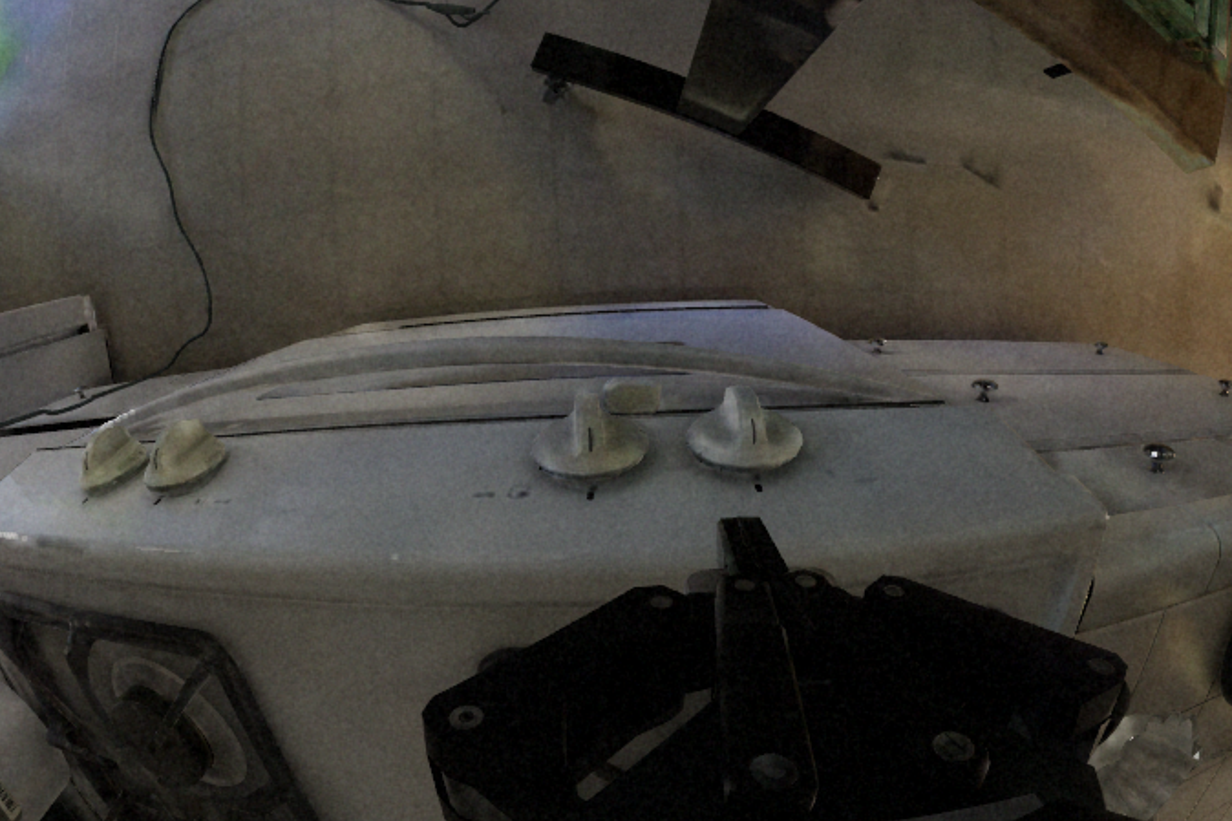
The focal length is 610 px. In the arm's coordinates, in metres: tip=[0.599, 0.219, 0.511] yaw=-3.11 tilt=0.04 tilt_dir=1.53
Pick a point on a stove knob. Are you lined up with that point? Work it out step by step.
Stove knob: at (183, 452)
Where the gripper would land: (659, 326)
Gap right in the image ≈ -0.298 m
Gap up in the image ≈ -0.016 m
Image right, in the arm's axes = (cos(yaw), sin(yaw)) = (cos(-3.11), sin(-3.11)) = (-1.000, -0.032)
Image up, in the arm's axes = (-sin(yaw), cos(yaw)) = (0.032, -1.000)
Move = gap right * image right + gap up * image up = -0.298 * (-1.000, -0.032) + (-0.016) * (0.032, -1.000) = (0.297, 0.026) m
Goal = tip + move = (0.599, 0.219) + (0.297, 0.026) = (0.896, 0.245) m
Length of the move = sqrt(0.297^2 + 0.026^2) = 0.298 m
Lined up (within 0.02 m)? 0.298 >= 0.02, so no
